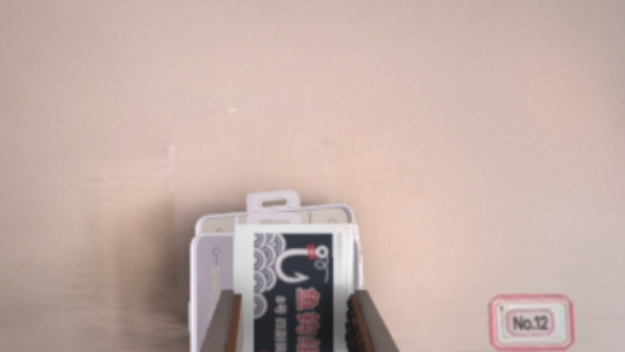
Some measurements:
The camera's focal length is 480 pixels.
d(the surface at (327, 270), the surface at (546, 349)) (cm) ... 11.5
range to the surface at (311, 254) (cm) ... 18.1
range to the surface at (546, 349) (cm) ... 22.1
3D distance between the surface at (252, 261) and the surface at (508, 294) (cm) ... 12.0
